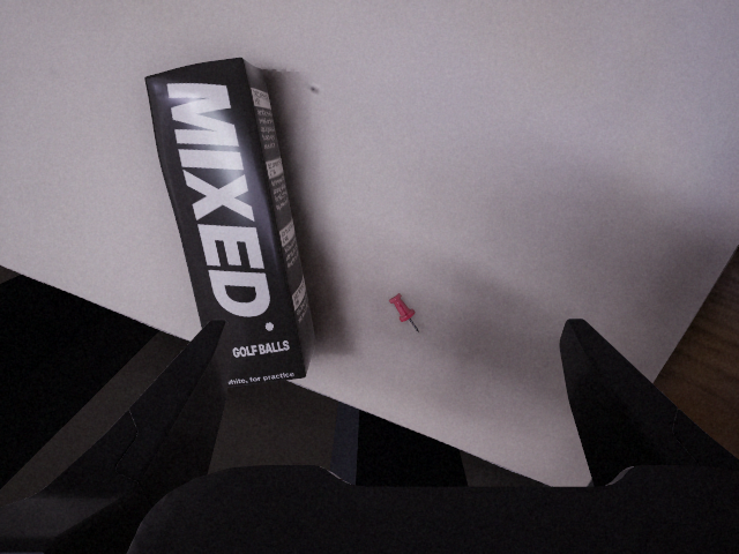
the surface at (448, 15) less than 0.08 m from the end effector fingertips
Nope
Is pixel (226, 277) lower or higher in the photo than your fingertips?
Higher
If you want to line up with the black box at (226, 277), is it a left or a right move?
Left
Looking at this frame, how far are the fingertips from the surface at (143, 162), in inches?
7.0 in
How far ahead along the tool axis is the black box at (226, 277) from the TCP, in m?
0.078 m
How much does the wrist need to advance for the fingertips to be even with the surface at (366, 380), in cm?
8.8 cm
